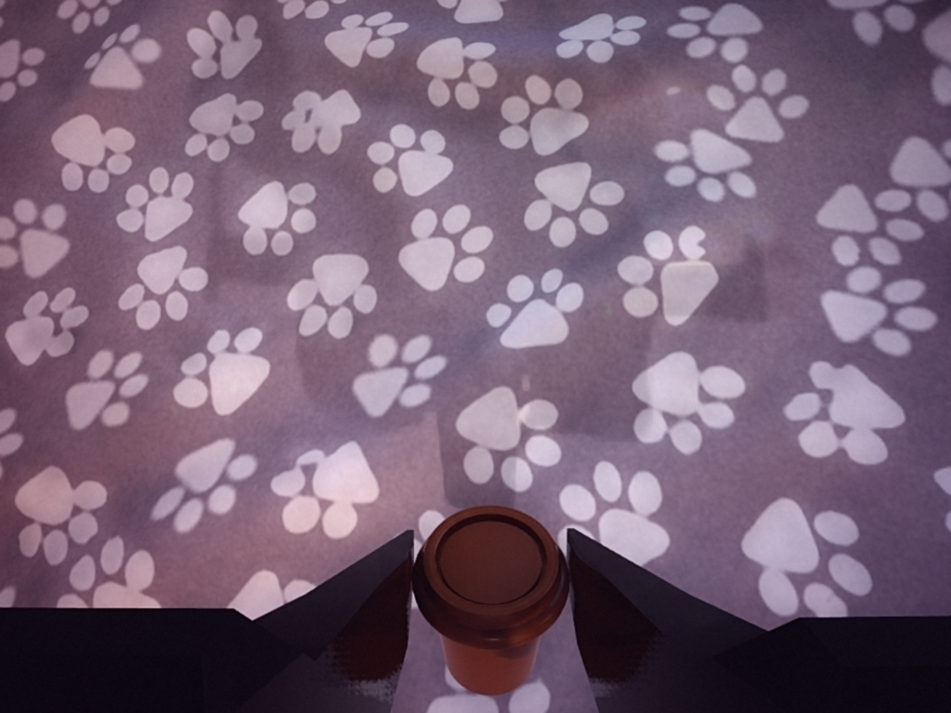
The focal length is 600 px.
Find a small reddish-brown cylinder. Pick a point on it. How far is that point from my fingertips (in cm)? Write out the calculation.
Where the fingertips would meet: pixel (490, 556), depth ≈ 12.3 cm
Small reddish-brown cylinder: pixel (487, 614), depth ≈ 10.4 cm
Forward = object depth - fingertip depth = 10.4 - 12.3 = -1.9 cm
Right of the fingertips ≈ -0.1 cm
Down from the fingertips ≈ 0.4 cm
Total distance = √(forward² + right² + down²) = √((-1.9)² + (-0.1)² + 0.4²) = 1.9 cm
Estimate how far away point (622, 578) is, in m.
0.092
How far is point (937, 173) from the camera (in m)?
0.191
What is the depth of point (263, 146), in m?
0.229
